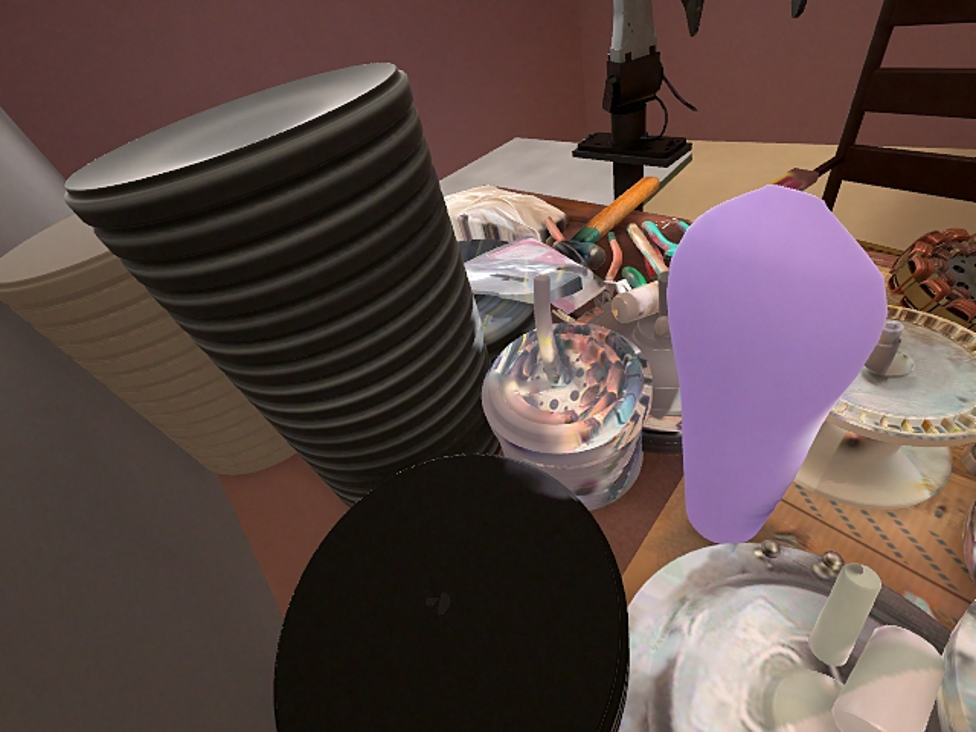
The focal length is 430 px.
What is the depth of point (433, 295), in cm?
27.9
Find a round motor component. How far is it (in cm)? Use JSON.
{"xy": [543, 392], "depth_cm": 32.4}
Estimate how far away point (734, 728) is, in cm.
19.6
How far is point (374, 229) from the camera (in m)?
0.233
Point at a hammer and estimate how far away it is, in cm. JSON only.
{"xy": [651, 185], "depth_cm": 68.6}
